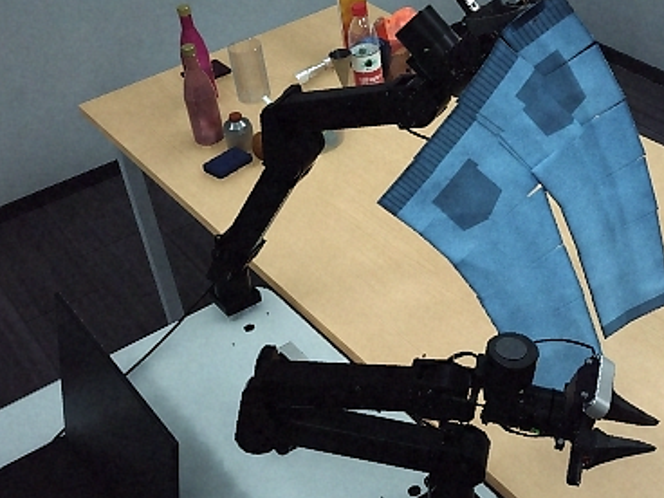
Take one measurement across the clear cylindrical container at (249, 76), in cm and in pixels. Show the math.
Actual size ≈ 15.1 cm
Endpoints: (242, 38), (255, 104)
Size in pixels = √((255 - 242)² + (104 - 38)²) = 67 px
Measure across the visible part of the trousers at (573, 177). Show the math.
Actual size ≈ 28.5 cm
Endpoints: (464, 279), (633, 122)
Size in pixels = √((633 - 464)² + (279 - 122)²) = 231 px
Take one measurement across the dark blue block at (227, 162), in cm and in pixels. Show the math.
Actual size ≈ 9.1 cm
Endpoints: (209, 173), (247, 151)
Size in pixels = √((247 - 209)² + (173 - 151)²) = 44 px
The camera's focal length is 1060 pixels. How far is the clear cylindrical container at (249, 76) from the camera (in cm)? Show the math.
Distance from the camera = focal length · actual size / size in pixels = 1060 · 15.1 / 67 = 238.9 cm
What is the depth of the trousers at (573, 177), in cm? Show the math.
Distance from the camera = focal length · actual size / size in pixels = 1060 · 28.5 / 231 = 130.8 cm
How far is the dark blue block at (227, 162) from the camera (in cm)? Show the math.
Distance from the camera = focal length · actual size / size in pixels = 1060 · 9.1 / 44 = 219.2 cm
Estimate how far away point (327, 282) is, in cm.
185.7
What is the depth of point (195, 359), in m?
1.73
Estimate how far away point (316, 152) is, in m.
1.56
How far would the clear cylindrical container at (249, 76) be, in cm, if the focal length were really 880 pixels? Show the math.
Distance from the camera = focal length · actual size / size in pixels = 880 · 15.1 / 67 = 198.3 cm
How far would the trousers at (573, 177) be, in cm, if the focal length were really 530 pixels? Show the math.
Distance from the camera = focal length · actual size / size in pixels = 530 · 28.5 / 231 = 65.4 cm
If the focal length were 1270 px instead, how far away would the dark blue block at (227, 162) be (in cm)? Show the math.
Distance from the camera = focal length · actual size / size in pixels = 1270 · 9.1 / 44 = 262.7 cm
